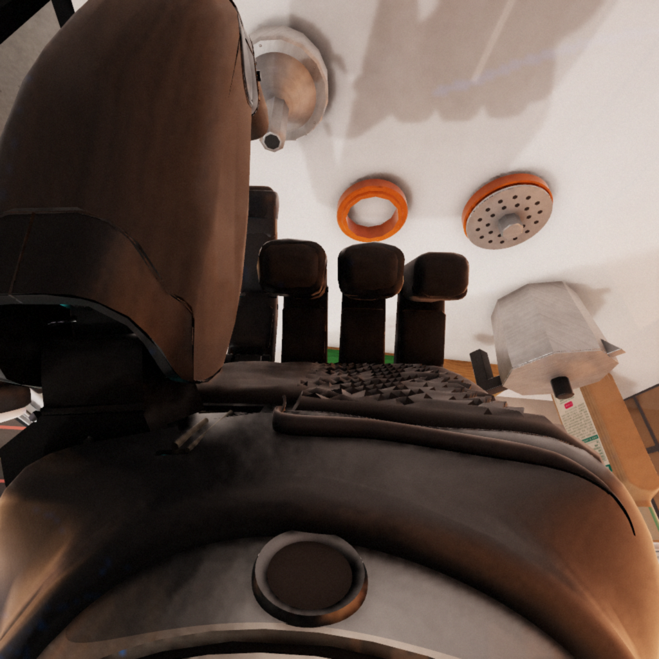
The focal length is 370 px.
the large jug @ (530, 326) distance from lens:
11.3 inches
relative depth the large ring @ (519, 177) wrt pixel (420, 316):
3.4 inches
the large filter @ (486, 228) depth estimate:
9.4 inches
